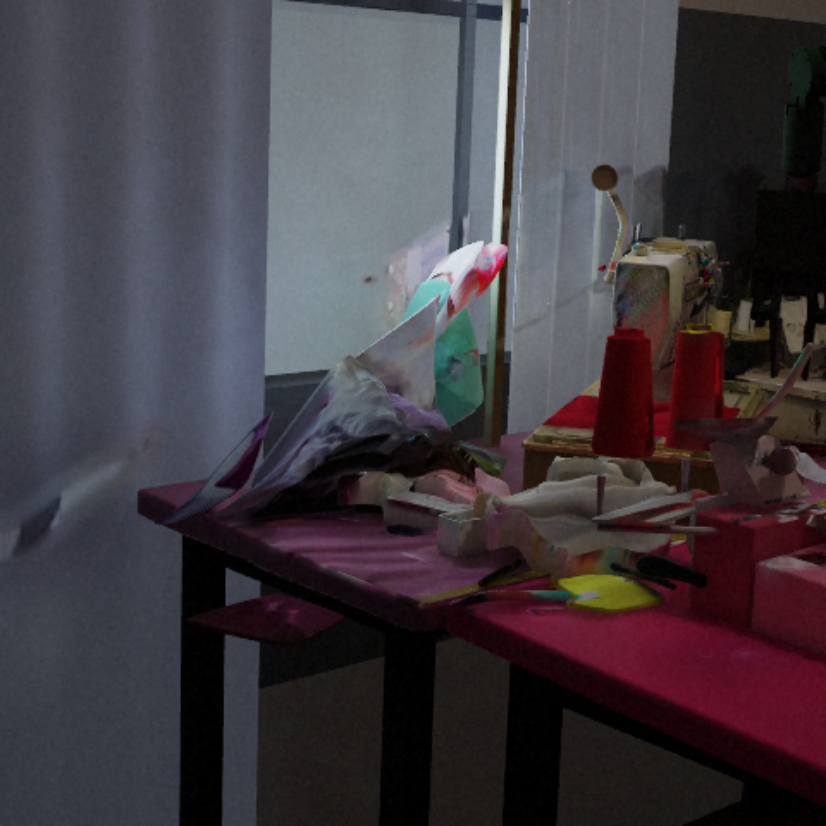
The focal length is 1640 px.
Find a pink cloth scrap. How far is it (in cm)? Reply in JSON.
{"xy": [439, 489], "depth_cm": 179.4}
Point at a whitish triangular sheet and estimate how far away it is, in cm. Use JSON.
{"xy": [412, 377], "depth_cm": 189.8}
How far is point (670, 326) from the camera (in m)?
1.853
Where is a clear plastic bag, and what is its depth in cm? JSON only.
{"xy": [370, 424], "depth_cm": 179.4}
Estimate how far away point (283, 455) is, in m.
1.794
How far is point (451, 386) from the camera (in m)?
2.007
